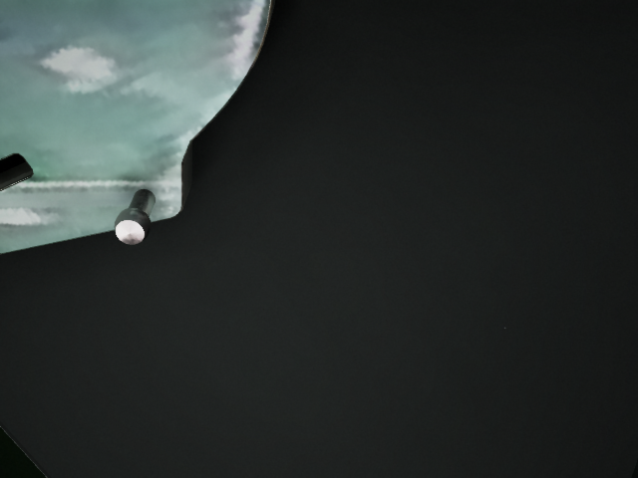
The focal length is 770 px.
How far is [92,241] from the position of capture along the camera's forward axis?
31.4 centimetres

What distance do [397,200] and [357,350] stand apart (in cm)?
7.7

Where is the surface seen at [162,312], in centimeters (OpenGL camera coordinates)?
(-6.8, -3.2, -33.3)

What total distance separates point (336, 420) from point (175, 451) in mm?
82

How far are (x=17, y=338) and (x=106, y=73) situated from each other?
0.147 m

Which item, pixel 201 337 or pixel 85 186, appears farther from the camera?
pixel 201 337

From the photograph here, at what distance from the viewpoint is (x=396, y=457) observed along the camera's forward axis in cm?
37.8

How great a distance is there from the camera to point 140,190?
0.276 m

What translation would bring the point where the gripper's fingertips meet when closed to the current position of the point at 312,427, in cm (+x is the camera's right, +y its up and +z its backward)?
(0.1, -6.8, -26.1)

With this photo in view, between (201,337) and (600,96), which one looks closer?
(600,96)

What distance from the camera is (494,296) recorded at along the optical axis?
0.324 metres

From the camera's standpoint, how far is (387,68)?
273 millimetres

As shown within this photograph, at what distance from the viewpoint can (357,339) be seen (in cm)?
33.8

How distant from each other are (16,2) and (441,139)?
152 millimetres

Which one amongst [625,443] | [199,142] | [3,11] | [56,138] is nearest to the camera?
[3,11]

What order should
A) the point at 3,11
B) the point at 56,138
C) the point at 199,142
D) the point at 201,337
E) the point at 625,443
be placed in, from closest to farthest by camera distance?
the point at 3,11 < the point at 56,138 < the point at 199,142 < the point at 201,337 < the point at 625,443

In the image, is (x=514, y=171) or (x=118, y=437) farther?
(x=118, y=437)

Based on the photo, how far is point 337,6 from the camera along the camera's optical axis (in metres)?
0.261

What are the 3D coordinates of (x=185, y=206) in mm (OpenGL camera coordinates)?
(-53, 13, -305)

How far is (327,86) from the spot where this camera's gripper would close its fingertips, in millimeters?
187

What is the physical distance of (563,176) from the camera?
0.294 metres

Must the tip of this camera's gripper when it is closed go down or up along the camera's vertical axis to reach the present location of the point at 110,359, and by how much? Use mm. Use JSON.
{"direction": "down", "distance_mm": 32}

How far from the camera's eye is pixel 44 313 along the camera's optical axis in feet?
1.098

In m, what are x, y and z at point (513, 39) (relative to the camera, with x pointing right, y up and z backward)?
(0.067, 0.069, -0.266)

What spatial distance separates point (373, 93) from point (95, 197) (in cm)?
10.8

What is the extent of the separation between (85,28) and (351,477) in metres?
0.251

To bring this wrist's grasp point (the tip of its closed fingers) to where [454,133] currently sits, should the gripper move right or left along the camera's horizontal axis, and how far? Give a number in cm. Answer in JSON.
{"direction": "right", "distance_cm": 5.4}
